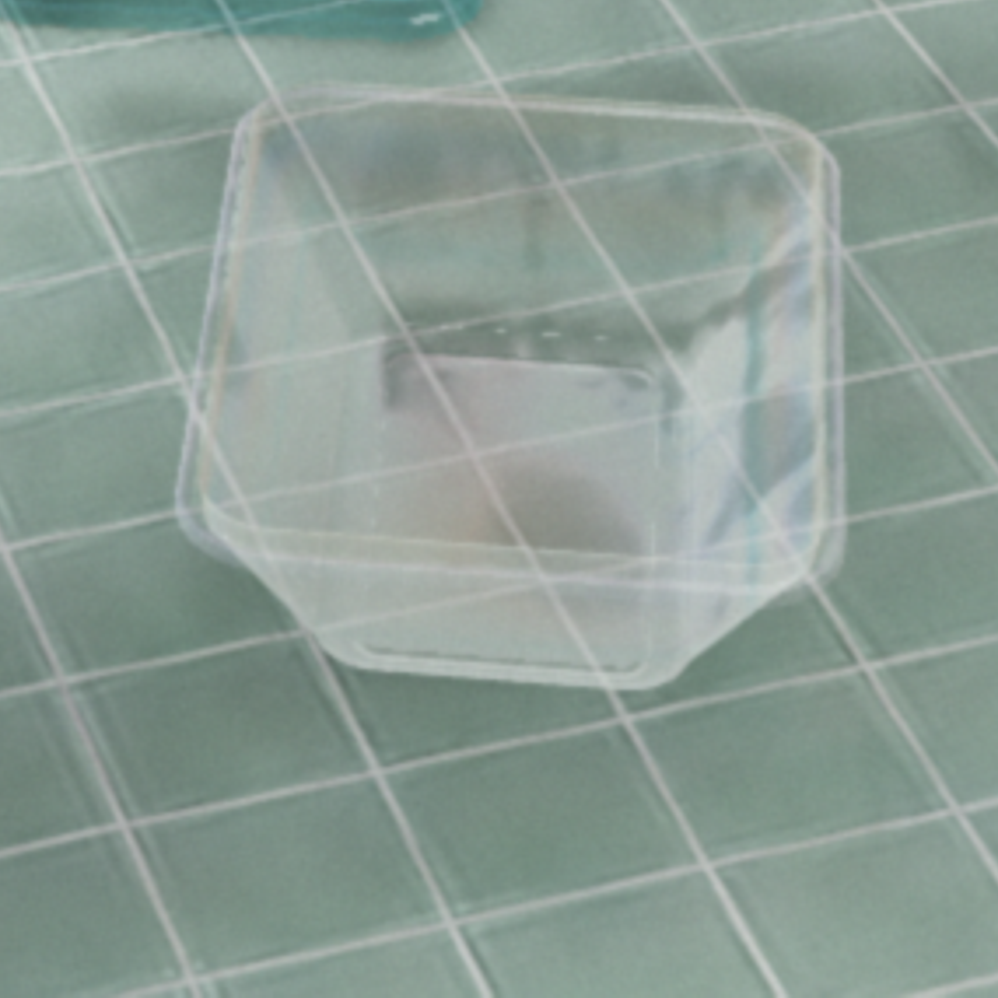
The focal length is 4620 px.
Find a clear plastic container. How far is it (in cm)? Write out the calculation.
Pixel: (467, 355)
Endpoints: (196, 367), (843, 409)
Span in the image = √((843 − 196)² + (409 − 367)²) = 648 px
Actual span ≈ 11.7 cm
Depth = focal length × actual span ÷ span in the image = 4620 × 11.7 ÷ 648 = 83.4 cm
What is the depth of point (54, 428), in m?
0.911
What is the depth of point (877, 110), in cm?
99.6
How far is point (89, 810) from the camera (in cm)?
82.5
